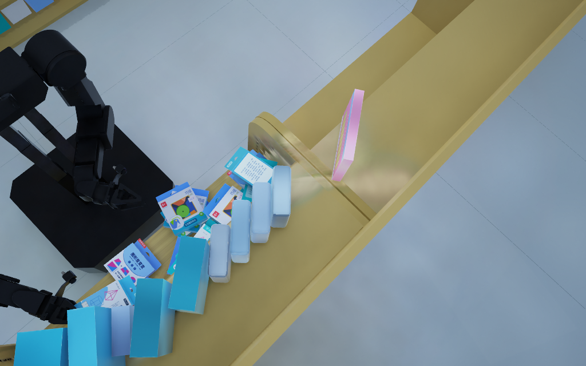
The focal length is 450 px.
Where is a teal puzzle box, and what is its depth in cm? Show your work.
Pixel: (178, 207)
Edges: (165, 216), (197, 199)
Span in the image = √((197 − 165)² + (216 − 199)²) = 36 px
Actual span ≈ 11.4 cm
Distance from the camera = focal length × actual span ÷ span in the image = 450 × 11.4 ÷ 36 = 142.5 cm
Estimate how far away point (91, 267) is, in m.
2.100
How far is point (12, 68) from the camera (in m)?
1.169
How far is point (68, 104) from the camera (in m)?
1.425
